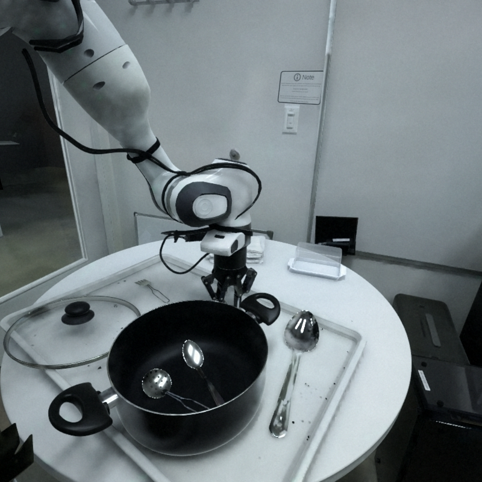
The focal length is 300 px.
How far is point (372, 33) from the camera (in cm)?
118.7
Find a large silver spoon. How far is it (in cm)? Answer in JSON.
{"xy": [297, 339], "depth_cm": 63.6}
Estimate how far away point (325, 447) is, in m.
0.434
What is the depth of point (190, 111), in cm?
157.8
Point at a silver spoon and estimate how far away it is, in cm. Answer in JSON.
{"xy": [192, 355], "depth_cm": 56.8}
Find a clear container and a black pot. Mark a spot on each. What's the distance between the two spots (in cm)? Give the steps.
Clear container: at (323, 262), depth ≈ 88.4 cm
Black pot: at (156, 336), depth ≈ 56.6 cm
Gap across the image ≈ 41.8 cm
Depth gap = 88.4 − 56.6 = 31.8 cm
Straight-line distance = √(gap across the image² + depth gap²) = √(41.8² + 31.8²) = 52.5 cm
